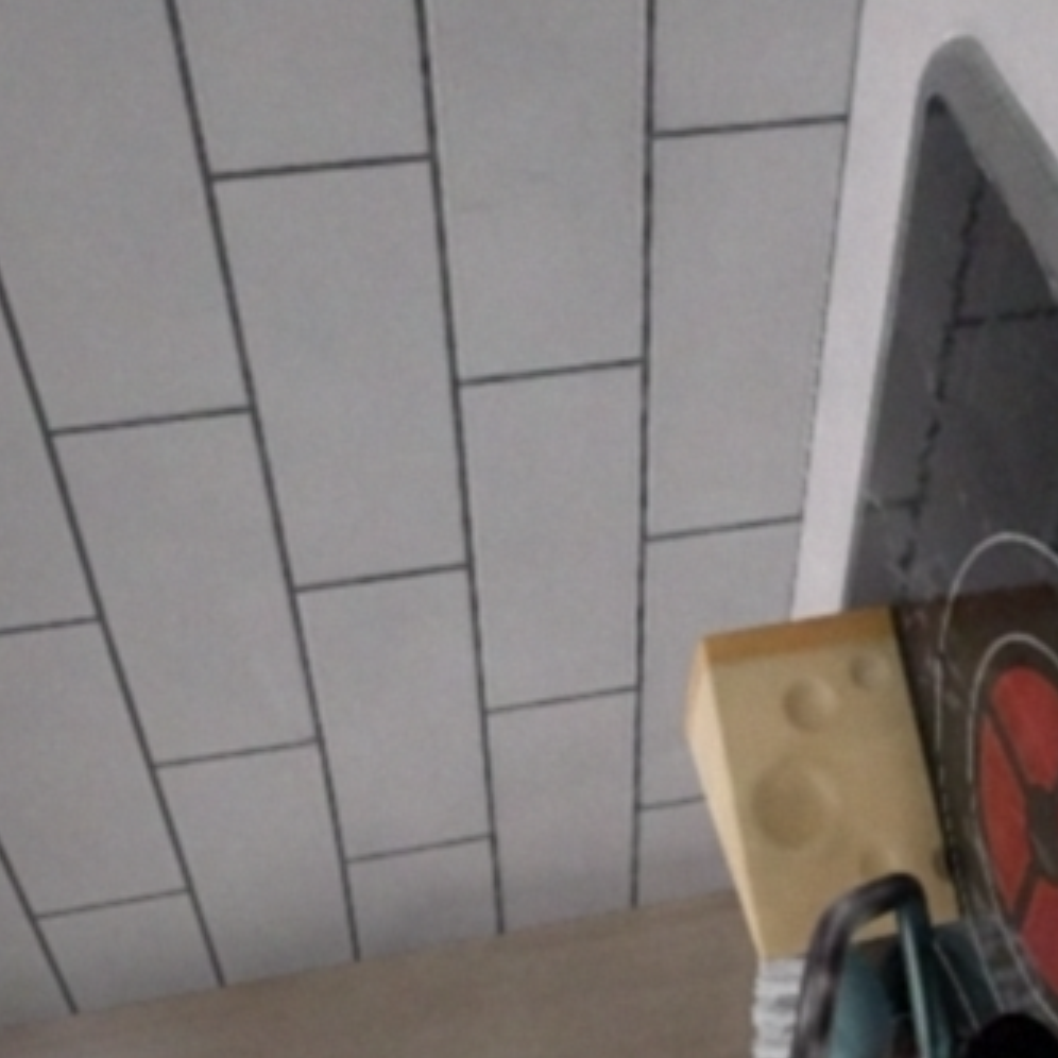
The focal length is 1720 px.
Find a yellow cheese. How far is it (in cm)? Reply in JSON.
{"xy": [801, 795], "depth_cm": 30.4}
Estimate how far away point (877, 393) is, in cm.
30.1
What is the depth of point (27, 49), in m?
0.260
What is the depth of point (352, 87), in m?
0.278
